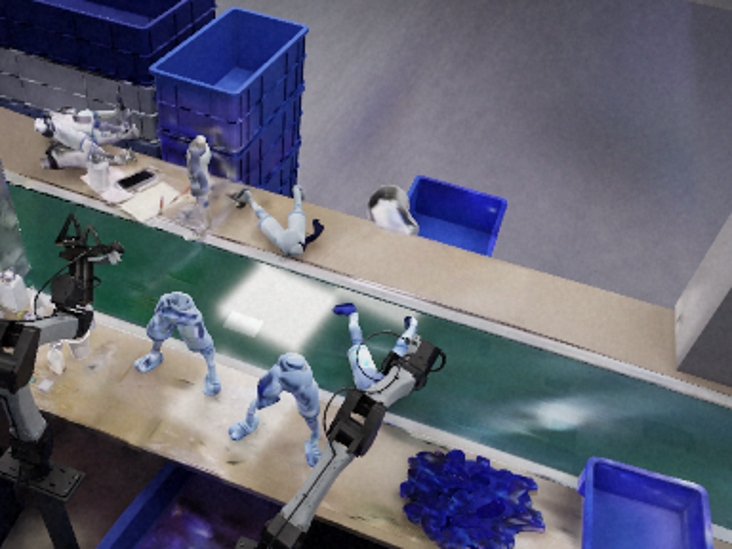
Q1. The spot at (262,75) farther than the figure legs at (161,325) by? Reply in plain English.
A1. Roughly 0.77 metres farther from the camera.

Q2. Compute the depth of the spot at (708,410) in camera coordinates. Reply in plain English.
A2. It's roughly 2.07 metres from the lens.

Q3. Is the distance from the camera to the spot at (122,52) greater than the distance to the spot at (429,338)? Reply YES or NO.
A3. YES.

